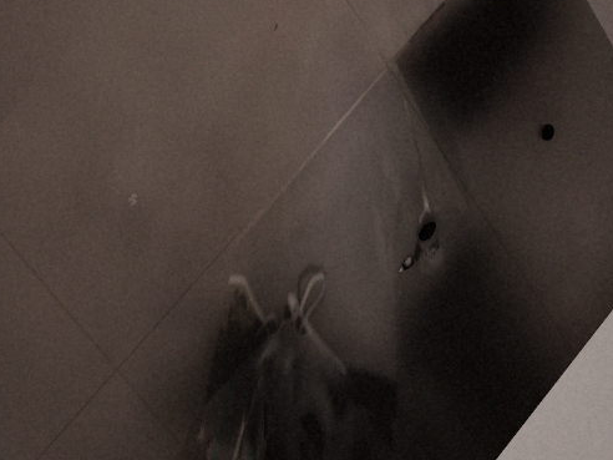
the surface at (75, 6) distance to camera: 3.64 m
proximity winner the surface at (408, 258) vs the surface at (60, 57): the surface at (60, 57)
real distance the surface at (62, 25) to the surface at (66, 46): 0.04 m
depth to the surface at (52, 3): 3.61 m
